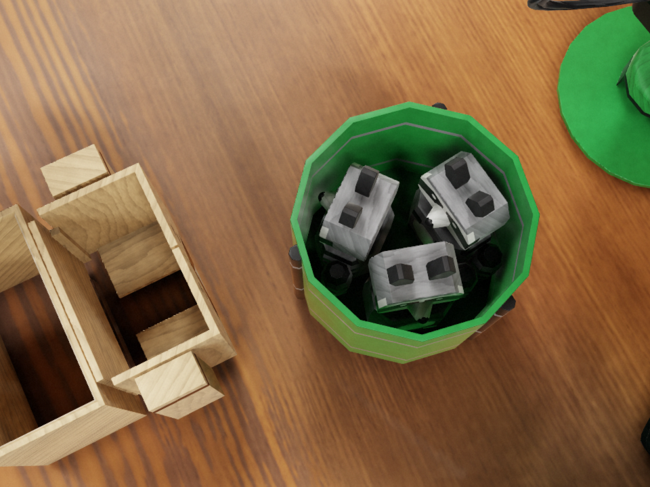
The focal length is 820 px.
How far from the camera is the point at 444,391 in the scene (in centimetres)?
36.0

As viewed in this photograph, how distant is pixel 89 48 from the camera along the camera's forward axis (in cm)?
40.1

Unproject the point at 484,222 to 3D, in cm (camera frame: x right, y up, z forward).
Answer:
(6.1, 0.8, 31.4)

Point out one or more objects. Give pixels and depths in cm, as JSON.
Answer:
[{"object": "raccoon", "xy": [365, 189], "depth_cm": 30.9}]

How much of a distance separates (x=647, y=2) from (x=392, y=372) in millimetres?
182

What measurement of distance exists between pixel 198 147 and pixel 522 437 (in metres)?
0.197

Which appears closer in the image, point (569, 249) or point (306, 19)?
point (569, 249)

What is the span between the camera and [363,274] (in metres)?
0.361

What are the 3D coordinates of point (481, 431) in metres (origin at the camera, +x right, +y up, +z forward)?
(0.068, -0.082, 0.356)

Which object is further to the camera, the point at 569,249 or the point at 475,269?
the point at 569,249

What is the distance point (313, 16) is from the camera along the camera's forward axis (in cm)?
40.6

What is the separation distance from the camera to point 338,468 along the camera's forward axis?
1.154 ft

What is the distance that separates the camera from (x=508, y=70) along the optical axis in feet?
1.311

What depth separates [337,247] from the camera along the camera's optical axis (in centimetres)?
32.4

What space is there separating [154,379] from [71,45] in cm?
19.2

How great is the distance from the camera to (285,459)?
1.157 ft

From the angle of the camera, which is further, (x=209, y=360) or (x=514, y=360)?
(x=514, y=360)

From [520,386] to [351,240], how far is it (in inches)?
4.34
